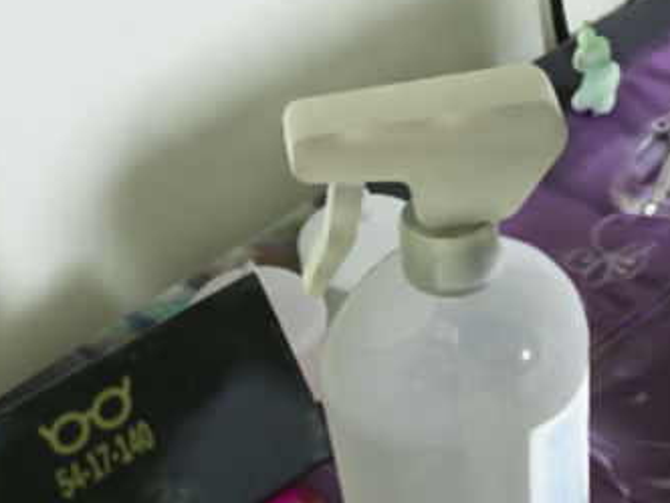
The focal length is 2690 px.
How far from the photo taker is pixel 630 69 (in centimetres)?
119.3

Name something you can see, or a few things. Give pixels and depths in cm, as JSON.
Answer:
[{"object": "spray bottle", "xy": [481, 423], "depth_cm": 79.4}, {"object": "pale green figurine", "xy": [596, 55], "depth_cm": 114.9}]

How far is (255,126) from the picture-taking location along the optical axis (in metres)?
1.132

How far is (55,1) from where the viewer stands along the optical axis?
102.2 centimetres

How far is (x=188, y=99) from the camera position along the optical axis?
43.17 inches

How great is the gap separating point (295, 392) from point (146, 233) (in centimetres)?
19.5

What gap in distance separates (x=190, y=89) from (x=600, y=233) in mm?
178

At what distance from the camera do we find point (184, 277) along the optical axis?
1144 mm

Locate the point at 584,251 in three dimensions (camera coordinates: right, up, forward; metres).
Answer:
(0.102, 0.000, 1.100)

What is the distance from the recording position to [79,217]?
108.4 cm

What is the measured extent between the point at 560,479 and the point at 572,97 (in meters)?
0.391

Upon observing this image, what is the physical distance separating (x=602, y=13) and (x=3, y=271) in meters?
0.344

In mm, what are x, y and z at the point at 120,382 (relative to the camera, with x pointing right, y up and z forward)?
(-72, -44, 909)

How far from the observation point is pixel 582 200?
1125 millimetres

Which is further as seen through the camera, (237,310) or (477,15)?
(477,15)

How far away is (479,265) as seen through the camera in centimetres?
78.6
